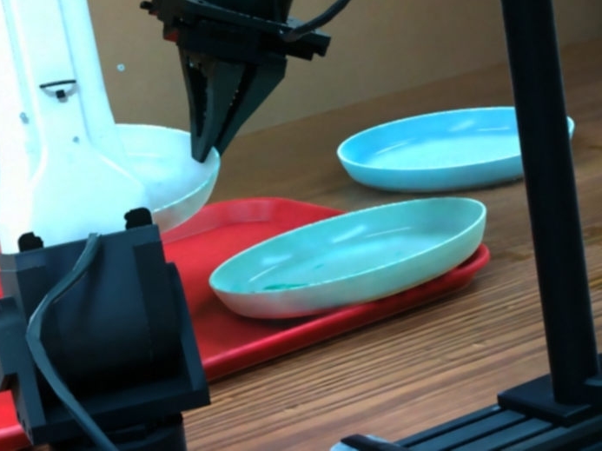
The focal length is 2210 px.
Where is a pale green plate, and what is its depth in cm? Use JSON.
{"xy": [380, 256], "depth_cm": 144.5}
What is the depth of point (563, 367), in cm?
109.7
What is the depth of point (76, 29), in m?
0.970
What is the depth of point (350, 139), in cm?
175.1
